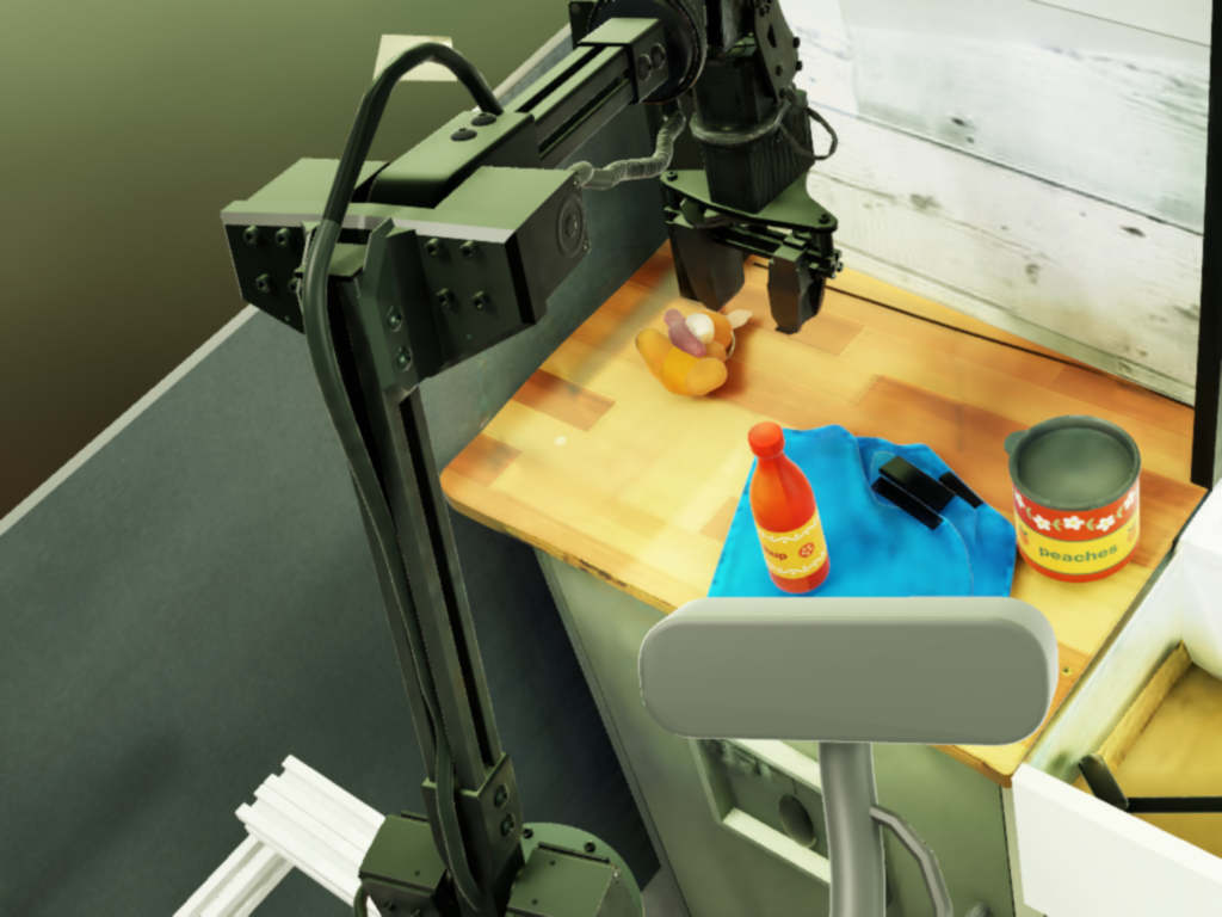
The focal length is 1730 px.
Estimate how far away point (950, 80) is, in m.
0.89
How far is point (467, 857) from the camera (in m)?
0.62
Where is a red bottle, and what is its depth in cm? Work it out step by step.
Location: (801, 554)
Edge pixels: (753, 514), (814, 499)
Apparent size = sqrt((814 - 753)^2 + (514 - 499)^2) = 63 px
Physical size: about 3.1 cm
Depth = focal length * physical size / apparent size = 1730 * 3.1 / 63 = 85.1 cm
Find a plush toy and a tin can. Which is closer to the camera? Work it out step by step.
Plush toy: at (698, 338), depth: about 100.0 cm
Tin can: at (1051, 549), depth: about 84.9 cm
Comparison: 84.9 < 100.0
Answer: tin can
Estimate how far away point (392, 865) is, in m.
0.65
